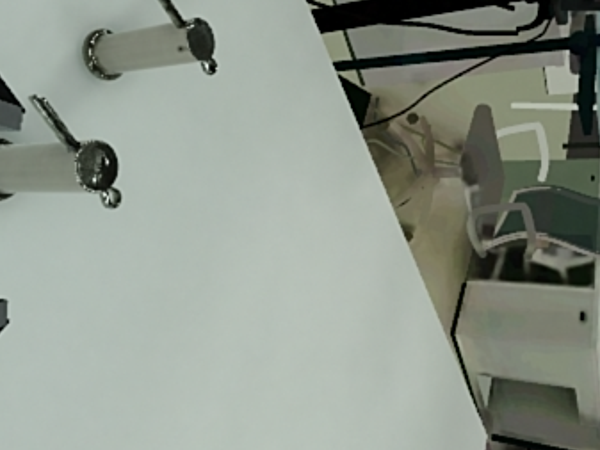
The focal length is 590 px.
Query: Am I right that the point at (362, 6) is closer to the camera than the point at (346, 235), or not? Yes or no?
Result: No.
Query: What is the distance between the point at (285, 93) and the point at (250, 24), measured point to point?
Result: 62 mm.
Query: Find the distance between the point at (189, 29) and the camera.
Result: 255 mm.
